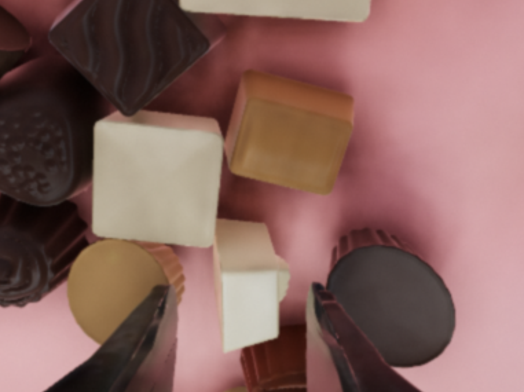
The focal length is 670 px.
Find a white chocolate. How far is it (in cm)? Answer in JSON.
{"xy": [239, 256], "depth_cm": 14.5}
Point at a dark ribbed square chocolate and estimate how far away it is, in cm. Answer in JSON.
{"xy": [118, 18], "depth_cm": 12.8}
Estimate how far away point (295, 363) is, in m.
0.163
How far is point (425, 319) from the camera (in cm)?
15.5
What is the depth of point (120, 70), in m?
0.131
